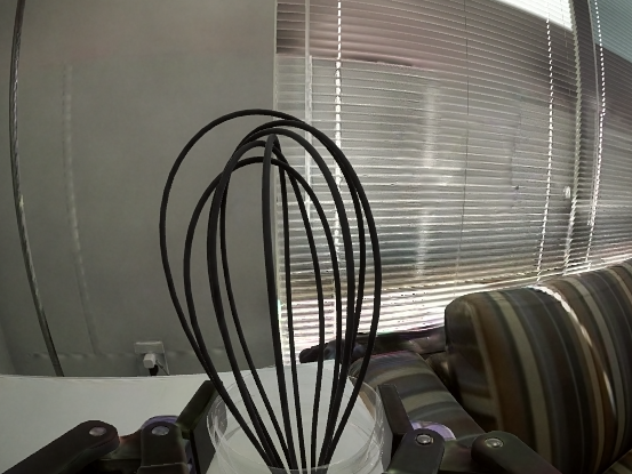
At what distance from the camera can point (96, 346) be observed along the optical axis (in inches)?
30.46

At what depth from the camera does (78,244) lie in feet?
2.354

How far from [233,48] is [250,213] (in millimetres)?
368

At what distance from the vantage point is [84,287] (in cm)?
73.9

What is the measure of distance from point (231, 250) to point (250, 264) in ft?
0.180

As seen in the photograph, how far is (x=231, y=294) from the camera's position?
135 mm

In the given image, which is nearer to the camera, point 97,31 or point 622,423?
point 622,423

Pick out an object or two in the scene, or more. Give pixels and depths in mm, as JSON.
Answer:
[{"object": "black whisk", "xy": [212, 265], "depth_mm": 95}]

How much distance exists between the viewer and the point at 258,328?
0.862 meters

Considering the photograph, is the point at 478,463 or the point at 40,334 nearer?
the point at 478,463

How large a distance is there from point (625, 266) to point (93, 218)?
114.5 cm

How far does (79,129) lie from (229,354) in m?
0.800

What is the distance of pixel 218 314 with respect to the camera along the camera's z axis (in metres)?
0.096

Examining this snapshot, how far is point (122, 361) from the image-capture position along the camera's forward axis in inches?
31.40

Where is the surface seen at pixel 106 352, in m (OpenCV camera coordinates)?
(-0.524, 0.286, 0.783)

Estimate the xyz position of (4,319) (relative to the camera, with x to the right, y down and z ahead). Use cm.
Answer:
(-81.5, 21.0, 69.5)

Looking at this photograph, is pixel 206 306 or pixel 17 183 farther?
pixel 206 306

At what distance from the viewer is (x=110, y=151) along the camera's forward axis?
0.695m
